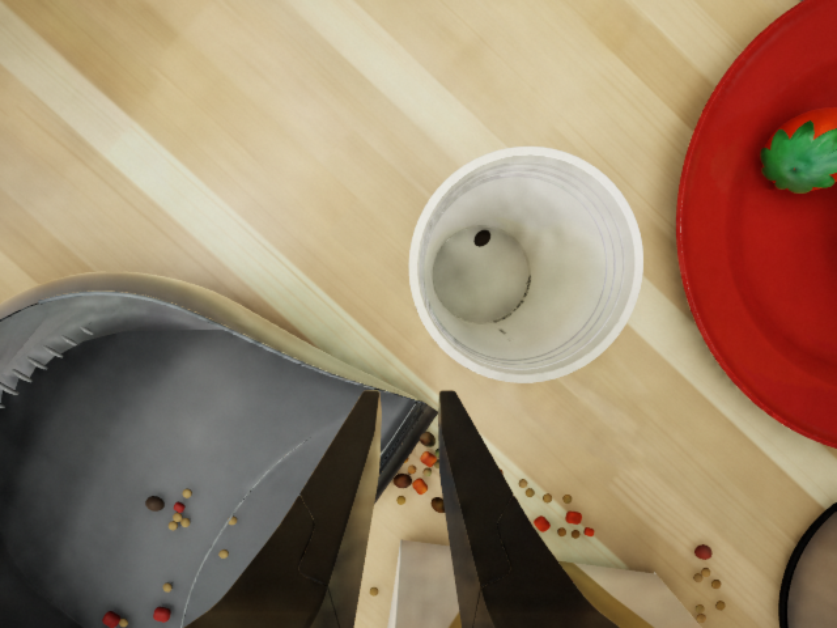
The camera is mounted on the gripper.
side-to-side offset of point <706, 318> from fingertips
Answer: right: 15.7 cm
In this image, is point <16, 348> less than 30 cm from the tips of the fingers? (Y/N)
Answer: Y
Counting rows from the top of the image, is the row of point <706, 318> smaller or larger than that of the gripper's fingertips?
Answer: smaller
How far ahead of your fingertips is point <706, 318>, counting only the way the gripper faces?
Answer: ~11.7 cm
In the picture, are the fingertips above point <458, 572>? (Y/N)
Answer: Y
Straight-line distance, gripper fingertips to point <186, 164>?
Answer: ~22.1 cm
